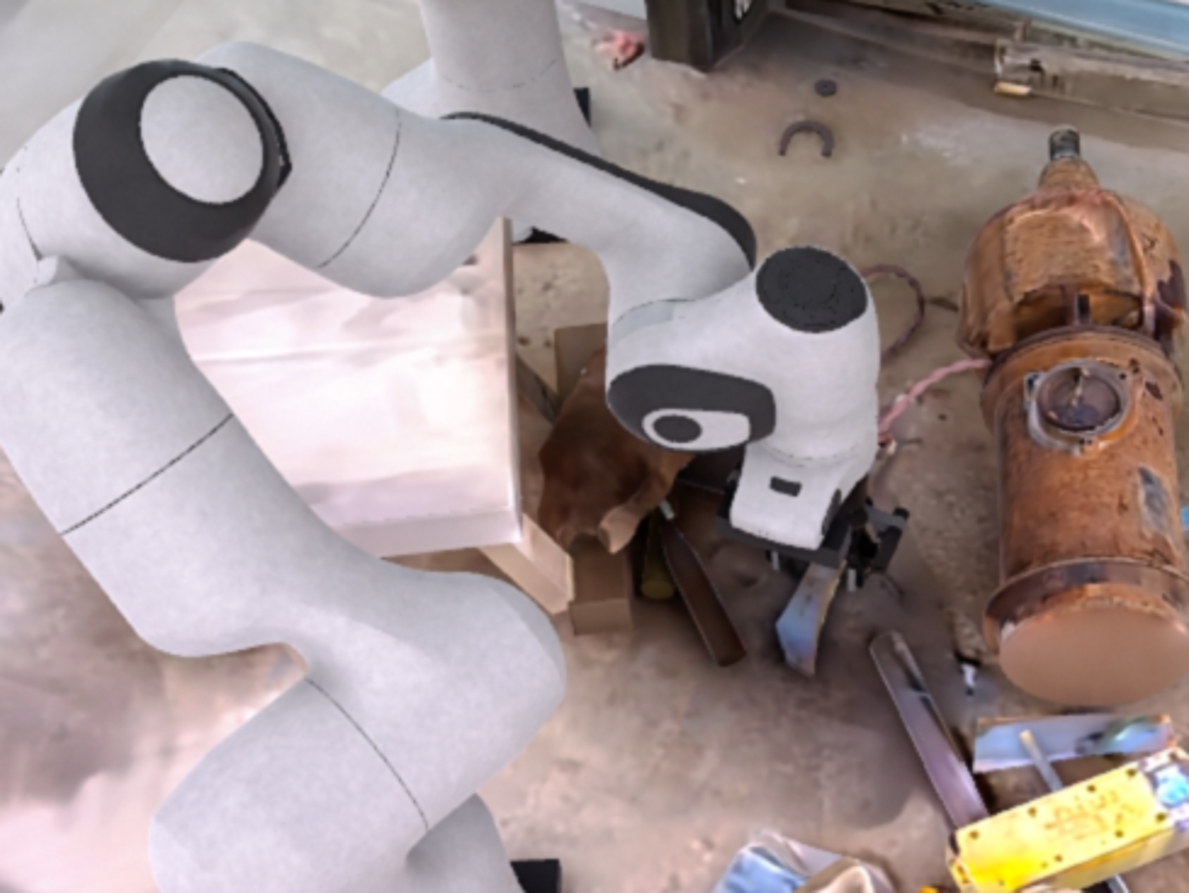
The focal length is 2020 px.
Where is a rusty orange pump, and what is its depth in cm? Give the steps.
Position in the image: (1092, 281)
Edges: (984, 422), (1181, 408)
Apparent span = √((1181 − 984)² + (422 − 408)²) = 197 px
True span ≈ 14.8 cm
Depth = focal length × true span ÷ apparent span = 2020 × 14.8 ÷ 197 = 151.8 cm
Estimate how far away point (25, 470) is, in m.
1.028
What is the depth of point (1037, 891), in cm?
129.9
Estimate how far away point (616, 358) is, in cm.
130.4
